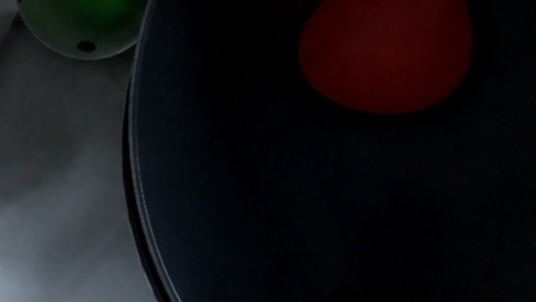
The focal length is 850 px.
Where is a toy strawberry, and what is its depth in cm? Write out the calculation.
Location: (422, 39)
Endpoints: (301, 70), (468, 14)
Size in pixels = √((468 − 301)² + (70 − 14)²) = 176 px
Physical size ≈ 4.5 cm
Distance = focal length × physical size / size in pixels = 850 × 4.5 / 176 = 21.7 cm
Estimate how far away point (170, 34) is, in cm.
20.9
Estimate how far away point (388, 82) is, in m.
0.214
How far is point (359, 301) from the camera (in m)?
0.239
